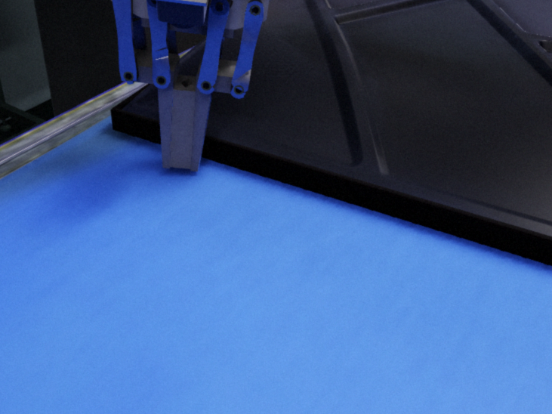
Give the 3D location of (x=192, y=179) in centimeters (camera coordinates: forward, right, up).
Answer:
(42.3, -5.4, 1.8)

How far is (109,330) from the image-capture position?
31.7 cm

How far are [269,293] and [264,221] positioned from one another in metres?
0.060

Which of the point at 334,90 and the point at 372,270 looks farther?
the point at 334,90

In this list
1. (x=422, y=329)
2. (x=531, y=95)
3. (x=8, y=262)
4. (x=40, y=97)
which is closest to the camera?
(x=422, y=329)

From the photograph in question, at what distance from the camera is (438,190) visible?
39.4 centimetres

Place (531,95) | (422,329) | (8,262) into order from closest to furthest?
(422,329) → (8,262) → (531,95)

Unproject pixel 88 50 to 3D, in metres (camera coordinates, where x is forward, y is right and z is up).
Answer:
(0.679, -0.196, 0.164)

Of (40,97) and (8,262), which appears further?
(40,97)

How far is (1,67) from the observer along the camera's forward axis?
1983mm

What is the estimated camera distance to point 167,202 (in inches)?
15.81

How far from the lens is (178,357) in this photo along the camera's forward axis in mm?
306

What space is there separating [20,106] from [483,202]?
1973 mm

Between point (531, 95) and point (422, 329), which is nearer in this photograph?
point (422, 329)

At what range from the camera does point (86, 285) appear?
0.341 meters

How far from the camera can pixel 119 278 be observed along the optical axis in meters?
0.346

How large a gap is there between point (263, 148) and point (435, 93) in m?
0.127

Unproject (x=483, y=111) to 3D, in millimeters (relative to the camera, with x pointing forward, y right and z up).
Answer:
(439, 137, 63)

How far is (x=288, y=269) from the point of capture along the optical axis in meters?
0.358

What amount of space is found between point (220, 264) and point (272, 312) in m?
0.045

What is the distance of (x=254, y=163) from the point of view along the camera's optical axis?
1.386 feet

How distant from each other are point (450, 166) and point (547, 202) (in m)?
0.058

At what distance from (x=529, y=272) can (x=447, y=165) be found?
3.18 inches
